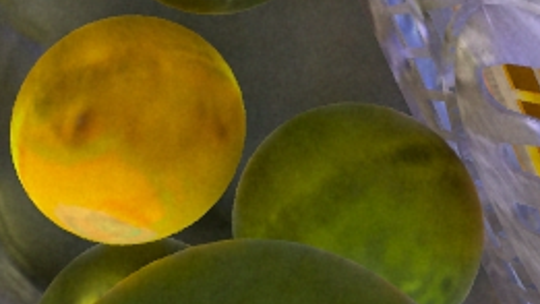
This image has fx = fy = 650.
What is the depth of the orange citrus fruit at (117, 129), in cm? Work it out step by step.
Actual span: about 5.4 cm
Endpoints: (10, 129), (246, 129)
Span in pixels = 246 - 10 = 236 px
Distance = focal length * actual span / span in pixels = 650 * 5.4 / 236 = 14.9 cm
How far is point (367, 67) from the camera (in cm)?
19.7
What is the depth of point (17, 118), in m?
0.148
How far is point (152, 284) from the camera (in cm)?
7.5
